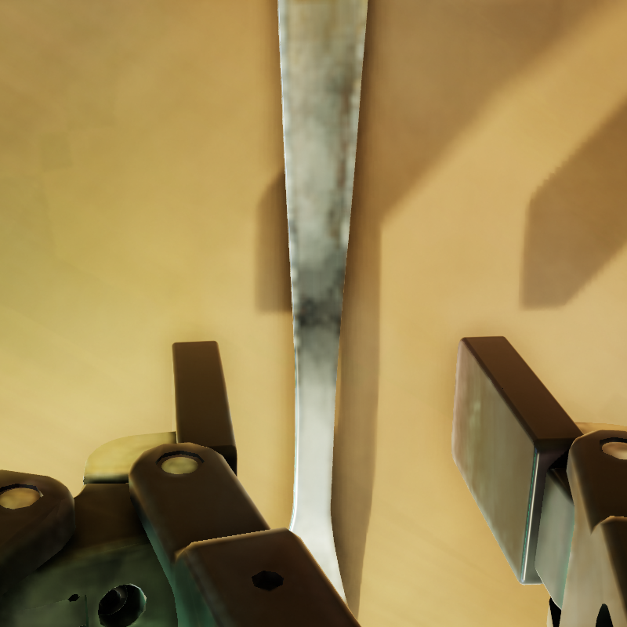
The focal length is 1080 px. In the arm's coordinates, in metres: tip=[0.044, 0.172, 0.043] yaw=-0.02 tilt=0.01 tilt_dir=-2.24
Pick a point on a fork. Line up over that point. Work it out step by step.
Fork: at (329, 129)
Spot straight below the gripper: (330, 379)
Offset right in the image ≈ -0.001 m
Offset up in the image ≈ 0.040 m
Image right, in the arm's axes = (cos(yaw), sin(yaw)) = (cos(-0.02), sin(-0.02)) = (1.000, -0.020)
Image up, in the arm's axes = (-sin(yaw), cos(yaw)) = (0.020, 1.000)
Move = offset right × image right + offset up × image up = -0.001 × (1.000, -0.020) + 0.040 × (0.020, 1.000) = (0.000, 0.040) m
New position = tip + move = (0.044, 0.172) + (0.000, 0.040) = (0.044, 0.212) m
Distance to move = √(0.000² + 0.040²) = 0.040 m
Lined up to begin with (within 0.02 m)? 0.040 ≥ 0.02, so no
